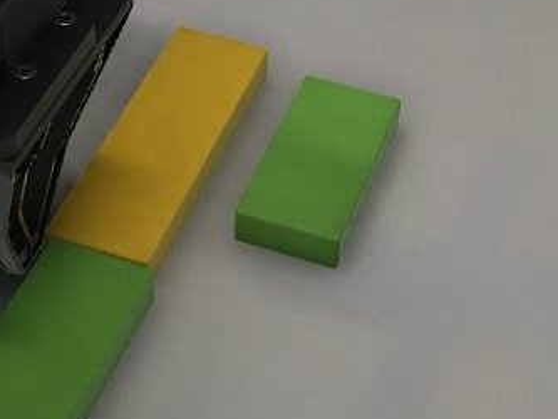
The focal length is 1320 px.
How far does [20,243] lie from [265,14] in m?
0.13

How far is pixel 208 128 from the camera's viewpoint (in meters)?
0.39

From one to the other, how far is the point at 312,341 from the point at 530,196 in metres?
0.09

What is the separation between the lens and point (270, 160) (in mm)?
382

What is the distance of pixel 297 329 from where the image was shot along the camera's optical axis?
14.04 inches

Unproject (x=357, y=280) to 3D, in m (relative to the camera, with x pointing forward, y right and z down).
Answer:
(0.369, 0.022, 0.020)

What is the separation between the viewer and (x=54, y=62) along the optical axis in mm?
302

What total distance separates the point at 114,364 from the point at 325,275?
6.6 centimetres

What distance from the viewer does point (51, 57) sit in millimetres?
303

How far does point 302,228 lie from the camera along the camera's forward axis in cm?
36.5

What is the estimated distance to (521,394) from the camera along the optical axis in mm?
345

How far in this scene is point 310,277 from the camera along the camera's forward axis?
369 mm

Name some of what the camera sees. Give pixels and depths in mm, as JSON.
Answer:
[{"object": "green block", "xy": [31, 356], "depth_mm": 332}, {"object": "orange block", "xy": [173, 129], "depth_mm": 390}]

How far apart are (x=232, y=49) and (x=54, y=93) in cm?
12.3

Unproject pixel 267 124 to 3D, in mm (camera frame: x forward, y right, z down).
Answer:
(411, -4, -26)
